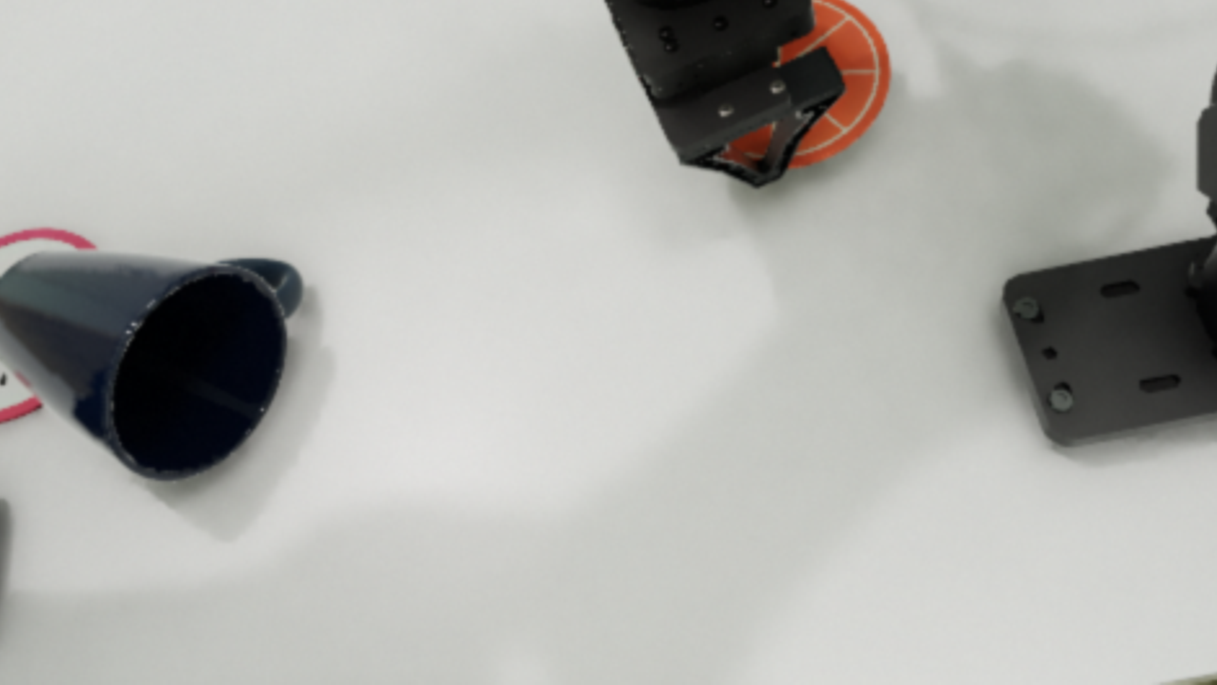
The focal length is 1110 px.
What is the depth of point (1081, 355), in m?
0.427
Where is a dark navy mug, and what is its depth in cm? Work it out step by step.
Location: (73, 342)
Opposite edges: (134, 472), (146, 253)
Size in the image = sqrt((146 - 134)^2 + (472 - 253)^2) = 219 px
Actual size: about 8.5 cm
Distance = focal length * actual size / size in the image = 1110 * 8.5 / 219 = 43.1 cm
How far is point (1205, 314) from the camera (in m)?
0.423
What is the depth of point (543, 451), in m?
0.453
